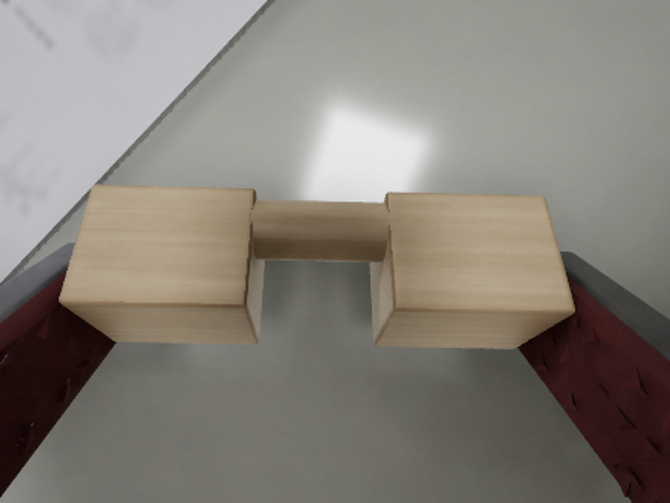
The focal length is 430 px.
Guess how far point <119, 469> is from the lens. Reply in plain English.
Point <119, 469> appears at a camera distance of 4.5 inches.
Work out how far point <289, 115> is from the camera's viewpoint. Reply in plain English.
The z-distance from the camera to point <289, 115> is 4.1 inches.
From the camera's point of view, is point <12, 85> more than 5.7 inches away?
No
